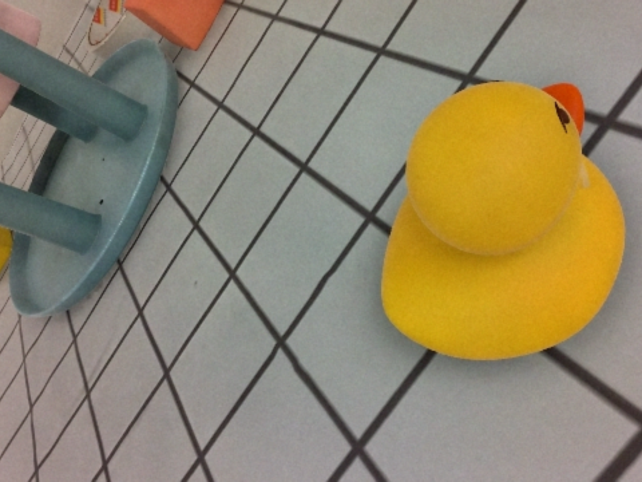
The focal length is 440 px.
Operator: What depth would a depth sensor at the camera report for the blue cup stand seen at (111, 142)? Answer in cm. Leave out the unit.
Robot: 27.9
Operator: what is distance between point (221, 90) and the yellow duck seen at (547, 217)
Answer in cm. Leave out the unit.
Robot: 18.3
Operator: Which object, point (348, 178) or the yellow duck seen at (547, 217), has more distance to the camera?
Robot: point (348, 178)
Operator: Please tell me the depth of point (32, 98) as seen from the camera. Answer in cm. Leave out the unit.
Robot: 27.6
